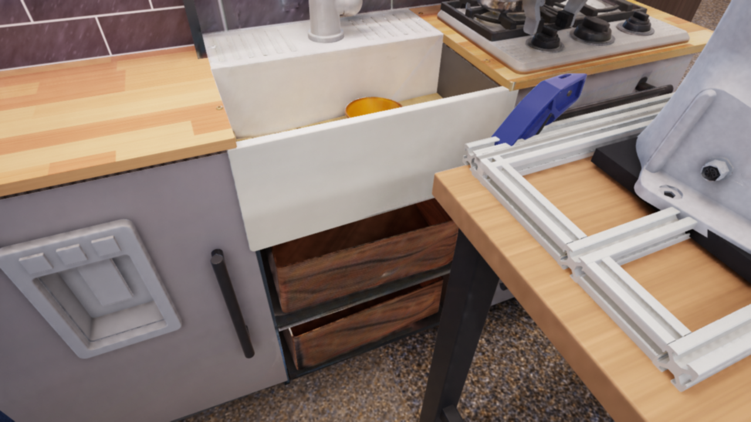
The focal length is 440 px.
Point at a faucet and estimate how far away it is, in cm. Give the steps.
Position in the image: (320, 15)
Edges: (310, 21), (340, 21)
Span in the image = 340 − 310 = 30 px
True span ≈ 4.0 cm
Distance = focal length × true span ÷ span in the image = 440 × 4.0 ÷ 30 = 58.7 cm
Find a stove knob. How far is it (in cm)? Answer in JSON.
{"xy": [547, 34], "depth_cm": 55.4}
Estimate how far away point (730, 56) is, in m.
0.298
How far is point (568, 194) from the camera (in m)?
0.366
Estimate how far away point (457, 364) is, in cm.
51.9
